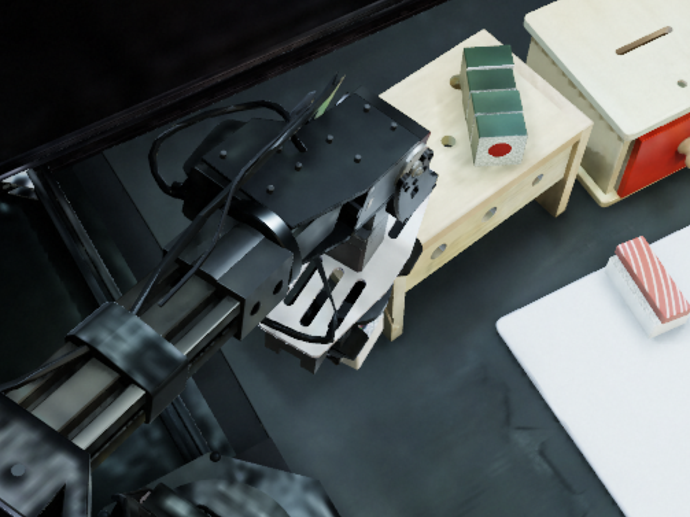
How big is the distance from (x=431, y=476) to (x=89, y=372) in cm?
46.7

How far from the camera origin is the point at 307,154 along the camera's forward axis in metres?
0.524

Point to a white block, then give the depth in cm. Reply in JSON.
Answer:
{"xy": [616, 268], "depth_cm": 91.8}

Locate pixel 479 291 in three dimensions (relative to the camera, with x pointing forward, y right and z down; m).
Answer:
(0.939, 0.113, 0.028)

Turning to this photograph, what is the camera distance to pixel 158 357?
44.0cm

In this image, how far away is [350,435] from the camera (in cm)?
87.1

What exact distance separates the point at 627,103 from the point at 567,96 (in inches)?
2.78

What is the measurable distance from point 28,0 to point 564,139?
1.408ft

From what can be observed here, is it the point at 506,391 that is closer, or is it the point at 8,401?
the point at 8,401

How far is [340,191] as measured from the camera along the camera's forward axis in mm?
515

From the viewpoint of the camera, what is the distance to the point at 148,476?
0.854 m

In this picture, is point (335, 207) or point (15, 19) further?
point (15, 19)

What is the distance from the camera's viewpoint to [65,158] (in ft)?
3.255

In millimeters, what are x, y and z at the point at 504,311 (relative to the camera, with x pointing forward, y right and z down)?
(929, 133, 45)

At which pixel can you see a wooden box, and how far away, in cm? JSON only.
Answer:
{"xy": [645, 76], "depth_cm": 92.2}

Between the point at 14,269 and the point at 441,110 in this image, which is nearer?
the point at 441,110

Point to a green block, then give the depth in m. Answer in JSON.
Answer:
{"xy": [502, 140], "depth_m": 0.822}

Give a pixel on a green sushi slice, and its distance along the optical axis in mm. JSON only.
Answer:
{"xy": [482, 100], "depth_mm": 836}

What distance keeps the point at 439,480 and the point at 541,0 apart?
51.7 cm

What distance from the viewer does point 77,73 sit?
0.955 m

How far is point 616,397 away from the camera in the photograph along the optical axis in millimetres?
883
